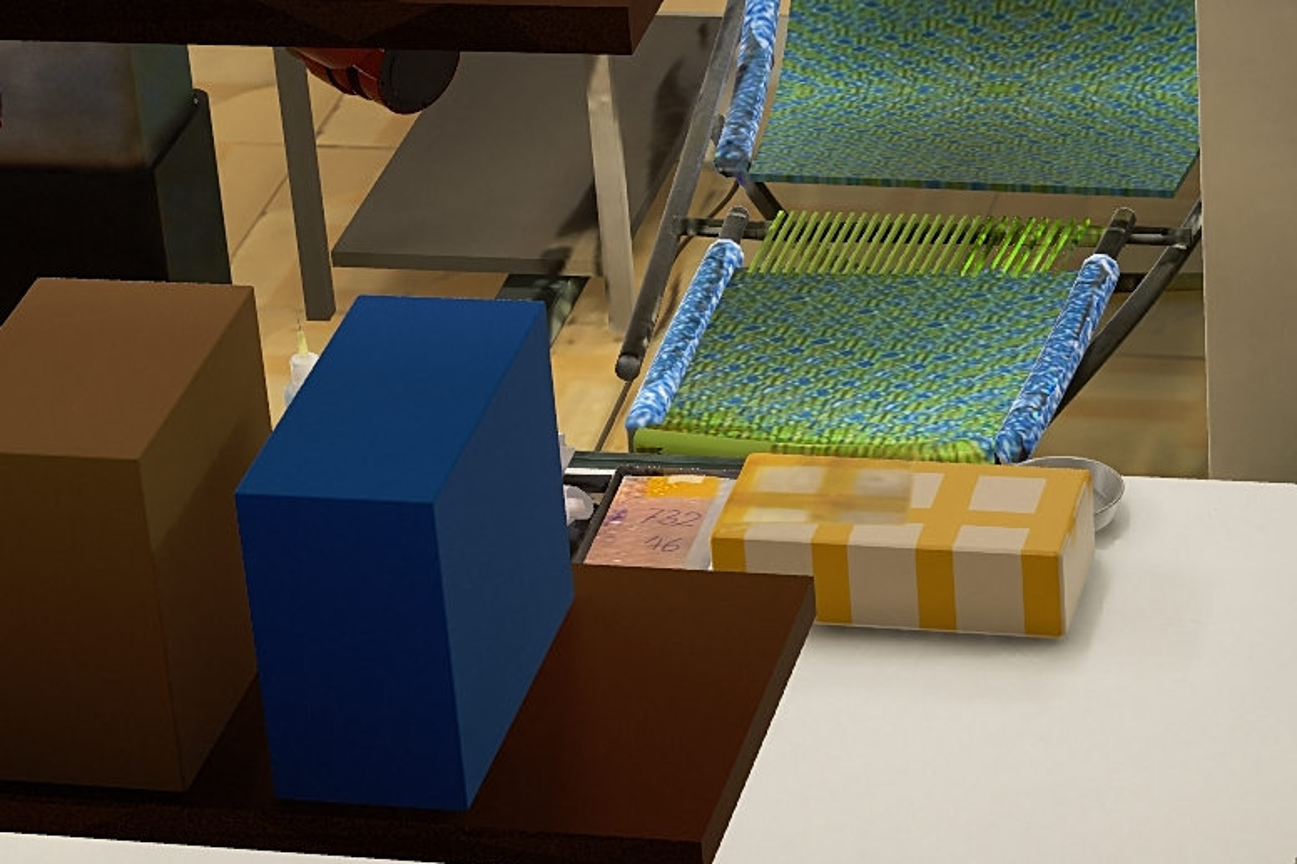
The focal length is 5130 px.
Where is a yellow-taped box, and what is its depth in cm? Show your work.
Position in the image: (879, 547)
Edge pixels: (710, 535), (1092, 555)
Size in pixels = sqrt((1092 - 710)^2 + (555 - 535)^2) = 383 px
True size: about 24.7 cm
Distance from the camera = focal length * true size / size in pixels = 5130 * 24.7 / 383 = 330.8 cm
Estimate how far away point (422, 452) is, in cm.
192.5
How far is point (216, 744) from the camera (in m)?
2.015
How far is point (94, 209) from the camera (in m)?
3.902
